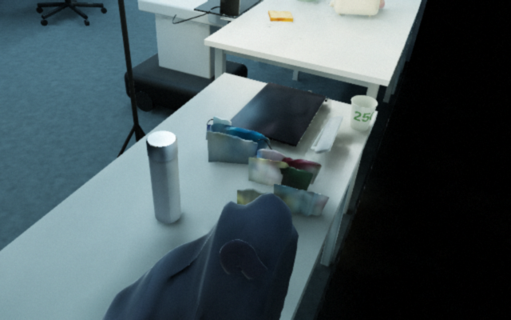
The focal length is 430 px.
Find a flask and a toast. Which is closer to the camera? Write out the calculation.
Flask: pixel (161, 185), depth: about 92.7 cm
Toast: pixel (274, 16), depth: about 212.6 cm
Depths: 92.7 < 212.6
Closer: flask
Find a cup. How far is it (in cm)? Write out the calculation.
Position in the image: (359, 116)
Endpoints: (362, 131), (364, 96)
Span in the image = sqrt((364 - 362)^2 + (131 - 96)^2) = 35 px
Actual span: about 11.4 cm
Depth = focal length * actual span / span in the image = 430 * 11.4 / 35 = 140.1 cm
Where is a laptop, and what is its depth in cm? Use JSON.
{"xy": [276, 120], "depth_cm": 135.0}
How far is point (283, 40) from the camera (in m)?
1.91
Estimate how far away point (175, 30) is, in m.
2.59
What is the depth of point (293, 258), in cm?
59.9
